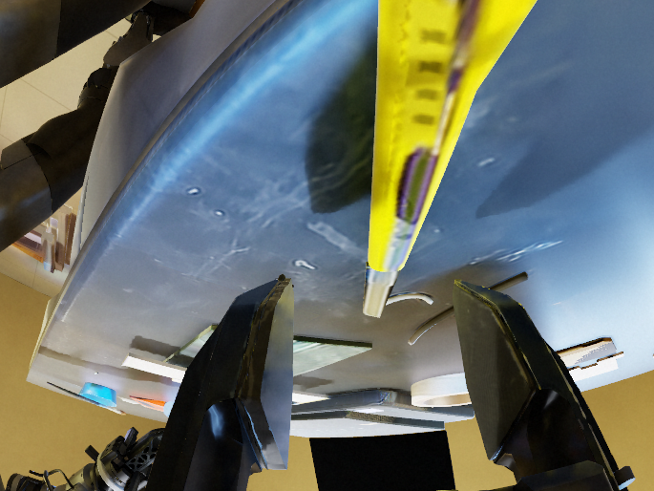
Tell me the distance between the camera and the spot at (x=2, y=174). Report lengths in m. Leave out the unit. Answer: 0.280
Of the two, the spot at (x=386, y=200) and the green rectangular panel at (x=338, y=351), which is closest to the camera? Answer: spot at (x=386, y=200)
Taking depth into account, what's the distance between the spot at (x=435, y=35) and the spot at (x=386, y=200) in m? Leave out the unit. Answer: 0.046
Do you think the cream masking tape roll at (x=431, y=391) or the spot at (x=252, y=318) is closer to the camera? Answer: spot at (x=252, y=318)
